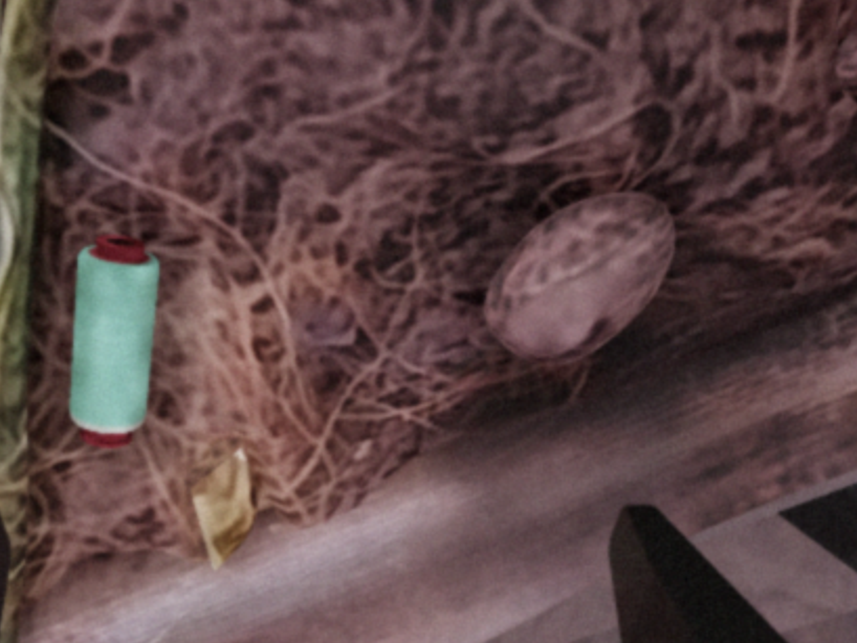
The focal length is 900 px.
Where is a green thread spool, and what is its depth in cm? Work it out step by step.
Location: (101, 292)
Opposite edges: (105, 447), (120, 236)
Apparent span = sqrt((120 - 105)**2 + (447 - 236)**2) = 212 px
Actual span ~ 5.5 cm
Depth = focal length * actual span / apparent span = 900 * 5.5 / 212 = 23.3 cm
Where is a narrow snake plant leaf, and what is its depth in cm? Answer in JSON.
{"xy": [17, 95], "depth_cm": 20.9}
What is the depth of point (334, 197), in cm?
21.2
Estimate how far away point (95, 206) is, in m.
0.232
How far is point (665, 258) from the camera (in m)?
0.211
